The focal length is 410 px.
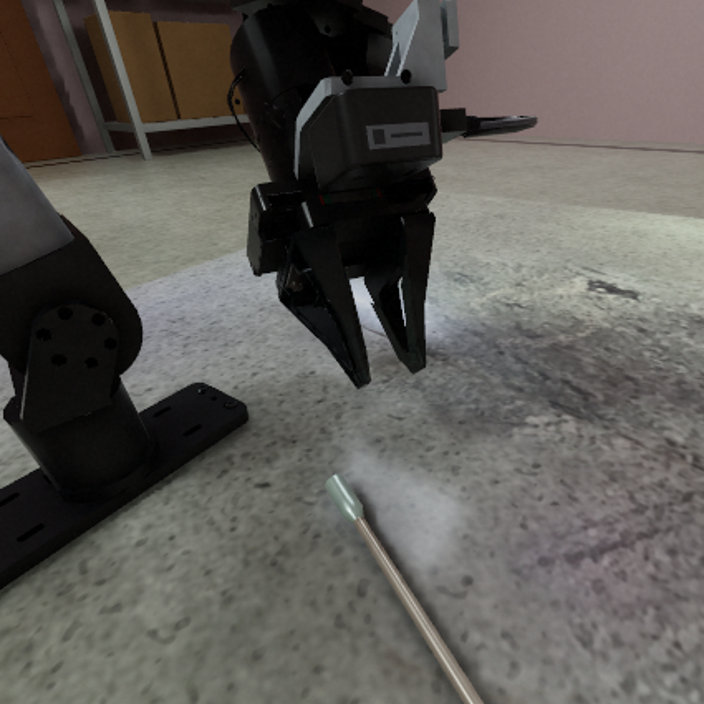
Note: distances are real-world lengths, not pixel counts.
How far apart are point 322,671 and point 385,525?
0.278 feet

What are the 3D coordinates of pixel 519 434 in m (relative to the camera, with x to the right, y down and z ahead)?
(0.126, 0.068, 0.295)

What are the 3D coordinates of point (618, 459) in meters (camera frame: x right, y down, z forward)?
(0.184, 0.079, 0.267)

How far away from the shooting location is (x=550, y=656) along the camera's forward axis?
0.163 metres

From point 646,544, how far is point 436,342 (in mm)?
253

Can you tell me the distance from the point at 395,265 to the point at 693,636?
0.774ft

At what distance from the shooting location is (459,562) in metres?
0.207

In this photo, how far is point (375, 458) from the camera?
0.927ft

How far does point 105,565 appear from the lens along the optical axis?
0.722ft

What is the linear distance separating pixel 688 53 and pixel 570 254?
1405mm

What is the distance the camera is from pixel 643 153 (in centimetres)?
139.7

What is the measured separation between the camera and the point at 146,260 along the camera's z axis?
0.700 m

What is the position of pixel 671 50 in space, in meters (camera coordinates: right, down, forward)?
(1.063, -0.939, 1.523)

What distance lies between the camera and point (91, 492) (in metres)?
0.247

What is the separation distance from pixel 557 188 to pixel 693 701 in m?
1.061

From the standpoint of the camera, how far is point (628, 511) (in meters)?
0.229

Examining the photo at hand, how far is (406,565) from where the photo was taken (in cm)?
20.8

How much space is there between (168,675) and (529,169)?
136.7 centimetres
